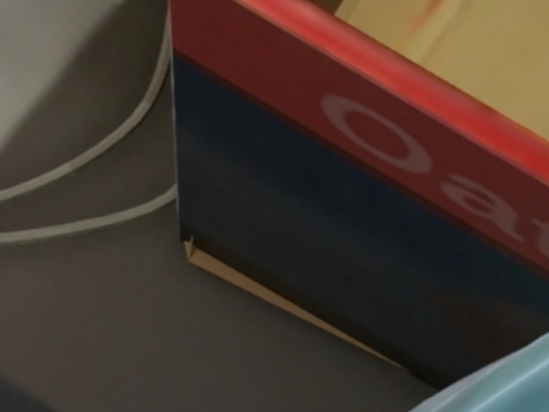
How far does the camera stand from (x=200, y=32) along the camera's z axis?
2.899ft

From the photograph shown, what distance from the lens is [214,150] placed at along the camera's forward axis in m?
0.966

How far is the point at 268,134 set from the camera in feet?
3.035

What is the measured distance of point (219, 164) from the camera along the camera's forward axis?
3.198 ft

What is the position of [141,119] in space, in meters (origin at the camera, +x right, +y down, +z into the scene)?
(-0.041, -0.027, 1.080)

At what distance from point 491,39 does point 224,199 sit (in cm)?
9.1

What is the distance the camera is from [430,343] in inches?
39.94

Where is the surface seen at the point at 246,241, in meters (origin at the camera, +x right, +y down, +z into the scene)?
(-0.008, 0.010, 1.027)

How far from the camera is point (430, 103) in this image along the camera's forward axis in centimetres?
83.6

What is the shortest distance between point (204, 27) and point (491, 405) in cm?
21.9

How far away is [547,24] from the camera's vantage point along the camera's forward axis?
98.2 centimetres

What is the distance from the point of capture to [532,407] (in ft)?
2.184

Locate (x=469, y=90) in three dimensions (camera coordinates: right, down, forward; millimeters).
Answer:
(55, -33, 976)

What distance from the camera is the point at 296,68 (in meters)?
0.866
